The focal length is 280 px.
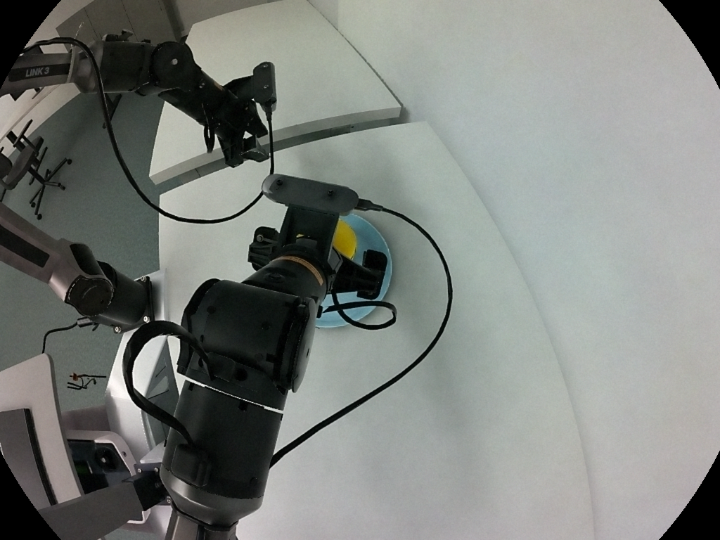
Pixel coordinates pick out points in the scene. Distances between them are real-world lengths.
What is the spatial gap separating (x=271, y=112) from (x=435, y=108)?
38.0 cm

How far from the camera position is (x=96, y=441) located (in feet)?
0.878

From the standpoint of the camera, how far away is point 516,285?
42.7 centimetres

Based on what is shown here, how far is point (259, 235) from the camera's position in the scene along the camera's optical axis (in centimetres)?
29.5

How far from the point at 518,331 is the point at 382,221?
0.294 metres

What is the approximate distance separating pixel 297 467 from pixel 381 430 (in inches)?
5.16

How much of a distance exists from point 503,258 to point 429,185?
7.40 inches

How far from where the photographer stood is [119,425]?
0.337 meters

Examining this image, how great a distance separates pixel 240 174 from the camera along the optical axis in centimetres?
47.5

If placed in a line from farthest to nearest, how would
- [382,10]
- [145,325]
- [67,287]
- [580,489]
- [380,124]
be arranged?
1. [380,124]
2. [382,10]
3. [580,489]
4. [67,287]
5. [145,325]

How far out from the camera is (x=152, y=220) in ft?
4.122

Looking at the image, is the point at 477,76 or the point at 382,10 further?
the point at 382,10

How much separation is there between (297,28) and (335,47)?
0.874 feet

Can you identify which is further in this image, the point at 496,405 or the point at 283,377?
the point at 496,405

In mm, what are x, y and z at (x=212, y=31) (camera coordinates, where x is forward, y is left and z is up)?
(771, 645, 1045)

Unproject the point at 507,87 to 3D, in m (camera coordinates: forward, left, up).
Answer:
(0.309, -0.219, 0.271)

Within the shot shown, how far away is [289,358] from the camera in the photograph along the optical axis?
0.122 meters

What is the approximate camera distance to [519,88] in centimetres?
28.8

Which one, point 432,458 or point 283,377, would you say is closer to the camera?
point 283,377

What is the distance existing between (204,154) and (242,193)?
166 mm

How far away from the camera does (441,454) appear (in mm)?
328

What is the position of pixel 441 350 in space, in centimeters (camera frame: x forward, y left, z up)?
(38.4, -12.0, -11.8)

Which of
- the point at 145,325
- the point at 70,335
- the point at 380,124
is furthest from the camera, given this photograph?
the point at 70,335
